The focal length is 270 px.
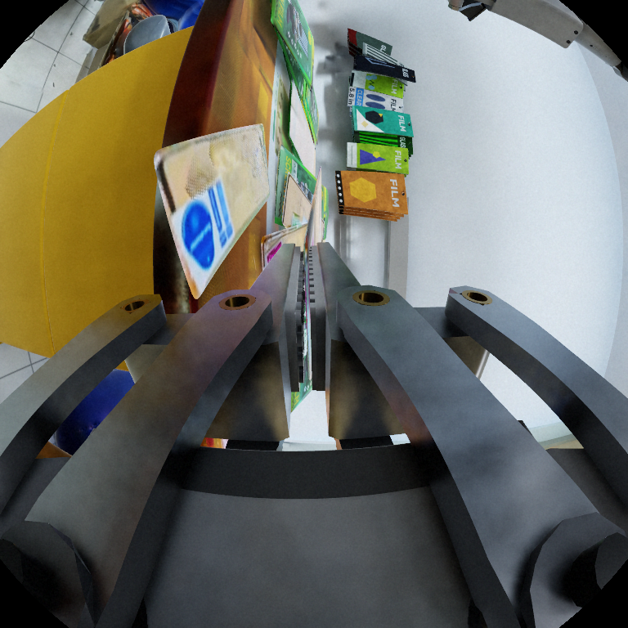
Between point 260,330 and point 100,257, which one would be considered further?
point 100,257

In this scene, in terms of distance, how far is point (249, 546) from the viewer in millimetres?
15

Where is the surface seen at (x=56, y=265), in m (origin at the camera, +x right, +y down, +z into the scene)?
(-0.350, -0.066, 0.253)

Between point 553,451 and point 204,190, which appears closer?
point 553,451

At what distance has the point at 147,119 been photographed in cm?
20.7

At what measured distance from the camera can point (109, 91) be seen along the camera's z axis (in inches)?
7.84

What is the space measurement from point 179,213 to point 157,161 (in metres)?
0.03

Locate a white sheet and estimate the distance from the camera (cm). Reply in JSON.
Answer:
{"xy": [305, 138], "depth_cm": 33.5}

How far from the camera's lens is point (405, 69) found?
583mm

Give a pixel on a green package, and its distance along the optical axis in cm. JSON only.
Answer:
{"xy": [296, 24], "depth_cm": 17.5}

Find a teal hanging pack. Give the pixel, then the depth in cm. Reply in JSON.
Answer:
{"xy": [371, 123], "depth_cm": 70.2}

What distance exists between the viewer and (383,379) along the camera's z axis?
0.095ft

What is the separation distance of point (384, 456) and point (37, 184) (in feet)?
1.74

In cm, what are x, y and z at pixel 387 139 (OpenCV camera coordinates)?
(23.1, -55.0, 72.3)

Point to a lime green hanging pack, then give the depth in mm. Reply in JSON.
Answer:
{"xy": [382, 159], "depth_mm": 719}

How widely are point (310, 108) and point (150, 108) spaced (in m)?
0.29

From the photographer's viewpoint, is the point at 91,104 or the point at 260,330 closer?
the point at 260,330

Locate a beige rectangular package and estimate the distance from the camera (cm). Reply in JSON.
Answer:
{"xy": [210, 212], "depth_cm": 13.2}

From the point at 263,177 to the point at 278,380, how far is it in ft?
0.74

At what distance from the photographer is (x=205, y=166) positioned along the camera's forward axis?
0.391 ft

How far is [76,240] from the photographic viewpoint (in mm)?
242

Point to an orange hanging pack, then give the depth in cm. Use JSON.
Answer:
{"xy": [365, 185], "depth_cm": 67.3}

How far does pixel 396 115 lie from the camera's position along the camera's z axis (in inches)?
27.07
